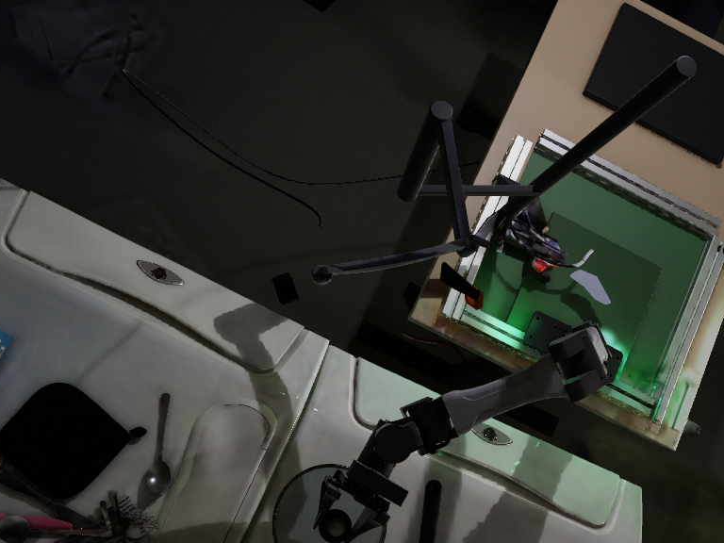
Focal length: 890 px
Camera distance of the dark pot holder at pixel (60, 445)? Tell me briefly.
About 1.49 m.
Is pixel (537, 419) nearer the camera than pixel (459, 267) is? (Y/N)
N.
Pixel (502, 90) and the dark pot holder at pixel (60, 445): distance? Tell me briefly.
Best guess: 1.81 m.
